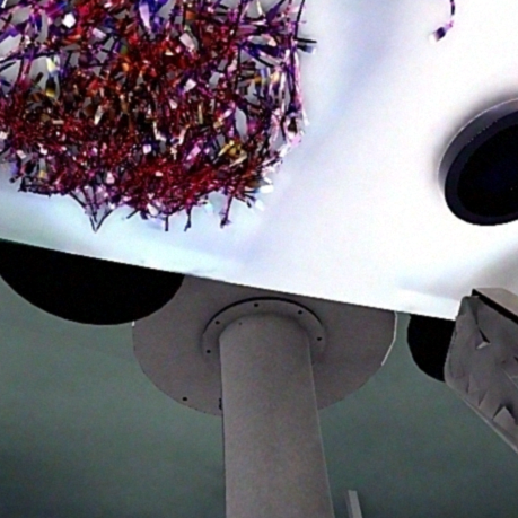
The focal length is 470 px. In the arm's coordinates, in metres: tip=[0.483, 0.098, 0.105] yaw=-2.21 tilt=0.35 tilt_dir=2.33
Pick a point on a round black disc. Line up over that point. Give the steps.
Round black disc: at (499, 183)
Going straight down, the gripper lands at: (213, 32)
Gap right in the picture ≈ 0.157 m
Gap up in the picture ≈ -0.072 m
Picture right, in the arm's axes = (cos(yaw), sin(yaw)) = (cos(-2.21), sin(-2.21)) = (-0.597, -0.803)
Picture up, in the arm's axes = (-sin(yaw), cos(yaw)) = (0.803, -0.597)
Move = gap right × picture right + gap up × picture up = 0.157 × (-0.597, -0.803) + (-0.072) × (0.803, -0.597) = (-0.152, -0.083) m
New position = tip + move = (0.483, 0.098) + (-0.152, -0.083) = (0.331, 0.015) m
Length of the move = √((-0.152)² + (-0.083)²) = 0.173 m
Lined up already (within 0.02 m)? 0.173 ≥ 0.02, so no
